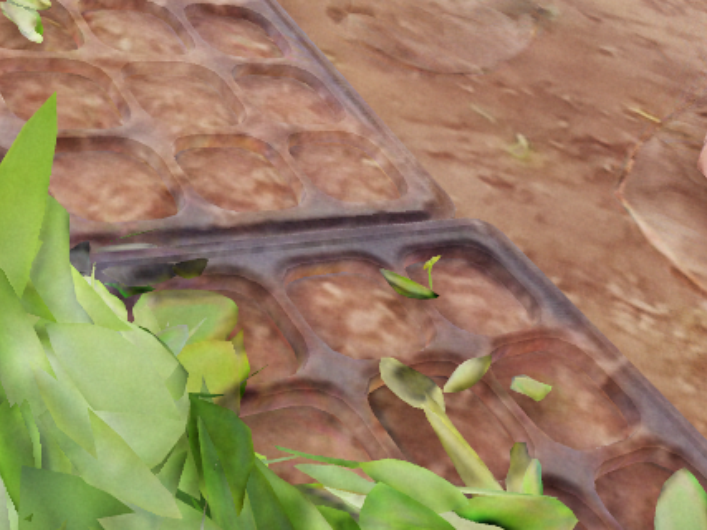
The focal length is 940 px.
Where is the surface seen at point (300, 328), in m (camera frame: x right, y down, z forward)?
(-0.013, 0.016, 0.237)

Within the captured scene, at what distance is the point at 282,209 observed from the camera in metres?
0.286

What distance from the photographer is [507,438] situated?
237mm

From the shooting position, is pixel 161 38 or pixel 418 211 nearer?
pixel 418 211

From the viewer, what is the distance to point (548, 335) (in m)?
0.273

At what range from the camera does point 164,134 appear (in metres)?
0.293

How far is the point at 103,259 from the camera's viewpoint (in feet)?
0.757

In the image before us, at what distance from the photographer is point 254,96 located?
337 mm

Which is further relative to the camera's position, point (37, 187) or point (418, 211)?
point (418, 211)

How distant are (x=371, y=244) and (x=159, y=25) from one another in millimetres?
135

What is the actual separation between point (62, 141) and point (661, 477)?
7.48 inches

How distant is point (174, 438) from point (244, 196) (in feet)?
0.742

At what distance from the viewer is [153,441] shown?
6.4 cm

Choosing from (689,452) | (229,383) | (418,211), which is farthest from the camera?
(418,211)

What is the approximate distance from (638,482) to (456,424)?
50 millimetres

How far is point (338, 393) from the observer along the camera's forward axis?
0.733 ft

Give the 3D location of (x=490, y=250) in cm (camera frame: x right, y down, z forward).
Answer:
(4.4, -0.4, 29.9)
